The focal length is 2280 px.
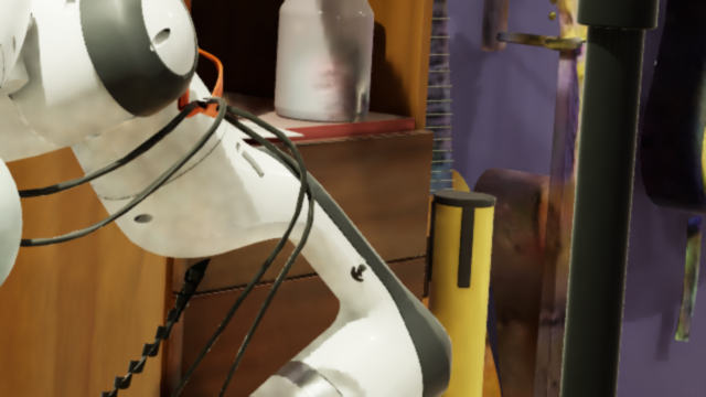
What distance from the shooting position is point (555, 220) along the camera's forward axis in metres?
2.94

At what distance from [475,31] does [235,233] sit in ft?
4.37

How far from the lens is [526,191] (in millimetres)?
2964

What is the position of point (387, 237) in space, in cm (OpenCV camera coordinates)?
(3.3, 3.7, 214.2)

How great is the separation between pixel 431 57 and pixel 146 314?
0.79 meters

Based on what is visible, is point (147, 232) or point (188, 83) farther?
point (147, 232)

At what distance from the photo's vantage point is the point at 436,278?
243.4 centimetres

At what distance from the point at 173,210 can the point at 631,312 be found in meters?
1.83

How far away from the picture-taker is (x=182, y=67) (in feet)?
5.00

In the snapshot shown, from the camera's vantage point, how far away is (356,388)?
176.2 centimetres

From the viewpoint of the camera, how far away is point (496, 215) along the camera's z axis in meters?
2.99

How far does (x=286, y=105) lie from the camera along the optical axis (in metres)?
2.10

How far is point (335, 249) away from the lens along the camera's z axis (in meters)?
1.75

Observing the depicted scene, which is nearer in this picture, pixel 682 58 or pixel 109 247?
pixel 109 247

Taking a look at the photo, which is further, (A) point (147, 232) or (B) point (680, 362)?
(B) point (680, 362)

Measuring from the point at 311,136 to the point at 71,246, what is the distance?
241 millimetres

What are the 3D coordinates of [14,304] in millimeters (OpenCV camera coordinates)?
(-301, 95, 2033)
